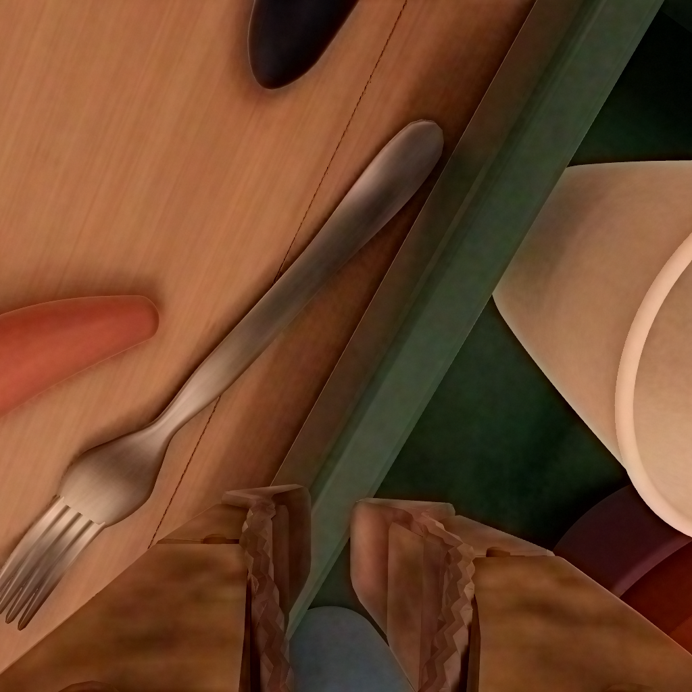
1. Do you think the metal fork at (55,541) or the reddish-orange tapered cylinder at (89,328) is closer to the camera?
The reddish-orange tapered cylinder.
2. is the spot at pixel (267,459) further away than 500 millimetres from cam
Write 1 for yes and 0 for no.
0
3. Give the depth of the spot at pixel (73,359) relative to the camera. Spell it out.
Two hundred seventeen millimetres.
